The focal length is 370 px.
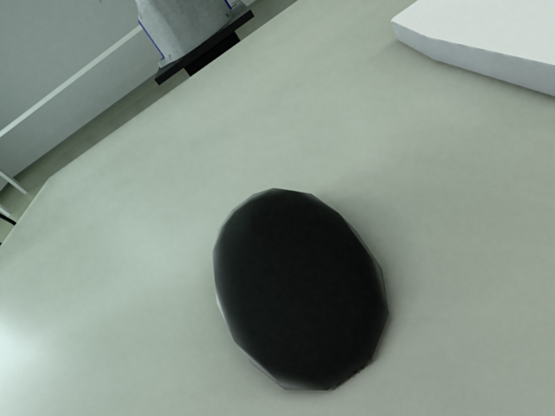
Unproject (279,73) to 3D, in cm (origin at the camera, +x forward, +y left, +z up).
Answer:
(33.5, -0.2, 12.1)

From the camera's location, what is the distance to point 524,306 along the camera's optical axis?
96 mm

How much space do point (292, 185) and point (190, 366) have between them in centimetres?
9.8

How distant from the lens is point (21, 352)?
0.746ft

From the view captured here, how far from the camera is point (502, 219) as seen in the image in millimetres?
117

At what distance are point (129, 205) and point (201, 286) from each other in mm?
160

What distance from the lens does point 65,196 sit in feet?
1.459

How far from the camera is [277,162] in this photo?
221 mm

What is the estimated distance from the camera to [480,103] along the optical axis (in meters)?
0.161

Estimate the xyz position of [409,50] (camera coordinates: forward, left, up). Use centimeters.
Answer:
(23.1, -8.2, 9.8)

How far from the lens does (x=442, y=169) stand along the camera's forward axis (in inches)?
5.73

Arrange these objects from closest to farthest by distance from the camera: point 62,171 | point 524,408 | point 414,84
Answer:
point 524,408 → point 414,84 → point 62,171

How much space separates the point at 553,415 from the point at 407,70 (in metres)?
0.184

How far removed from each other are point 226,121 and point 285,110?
0.241 feet

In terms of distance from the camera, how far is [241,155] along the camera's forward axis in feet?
0.840

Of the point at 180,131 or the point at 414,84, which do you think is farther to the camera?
the point at 180,131

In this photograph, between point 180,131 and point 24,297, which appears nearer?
point 24,297
